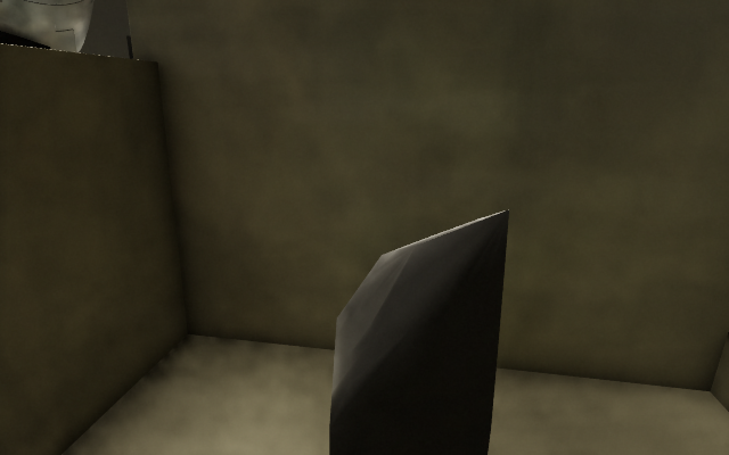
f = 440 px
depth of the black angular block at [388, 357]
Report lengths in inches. 4.2in
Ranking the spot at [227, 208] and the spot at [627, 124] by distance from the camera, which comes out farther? the spot at [227, 208]
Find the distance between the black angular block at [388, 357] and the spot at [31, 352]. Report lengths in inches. 6.2in
